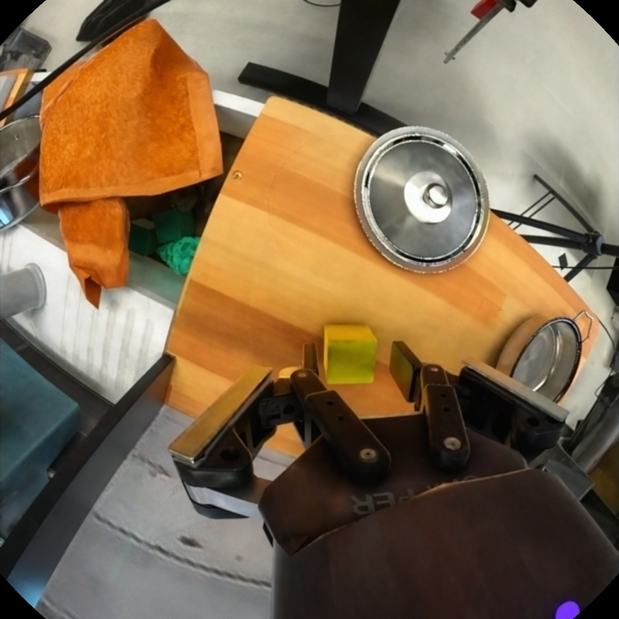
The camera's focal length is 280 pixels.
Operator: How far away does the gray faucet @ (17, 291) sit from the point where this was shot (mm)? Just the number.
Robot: 142
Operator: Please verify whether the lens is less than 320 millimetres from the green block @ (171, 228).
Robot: yep
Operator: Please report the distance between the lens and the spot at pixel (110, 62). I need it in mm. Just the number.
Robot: 103
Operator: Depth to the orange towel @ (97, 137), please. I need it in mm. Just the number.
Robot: 126
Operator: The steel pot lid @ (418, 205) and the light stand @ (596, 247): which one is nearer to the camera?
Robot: steel pot lid
